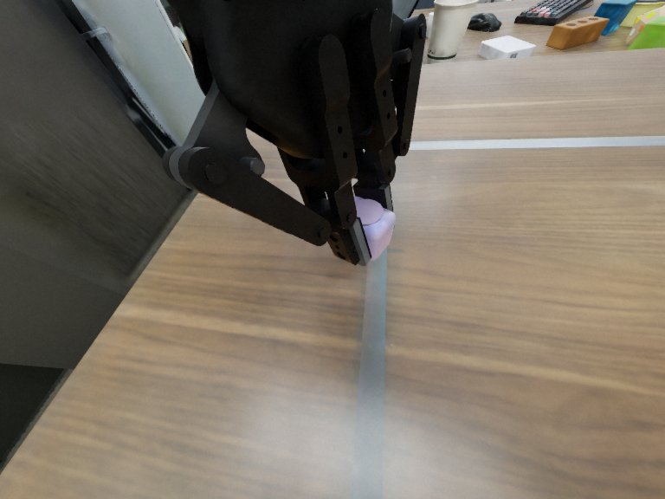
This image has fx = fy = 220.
In this picture, how far from the camera is the black computer mouse @ (487, 24)?
Its depth is about 622 mm.

In this picture, how far from the camera is the brown brick block @ (578, 29)?
Its depth is about 487 mm.

In this picture, how far from the camera is pixel (356, 479)?
Its depth is about 116 mm.

In this picture, how far from the camera is pixel (621, 80)?
Its depth is about 312 mm.

In this picture, how far from the camera is pixel (394, 268)?
Its depth is about 183 mm.

In this picture, how far from the camera is pixel (163, 215)?
Its depth is about 1396 mm.

i need the depth for pixel (293, 139)
Looks like 74 mm.

What's the range from the camera to pixel (384, 127)?
I'd estimate 95 mm.

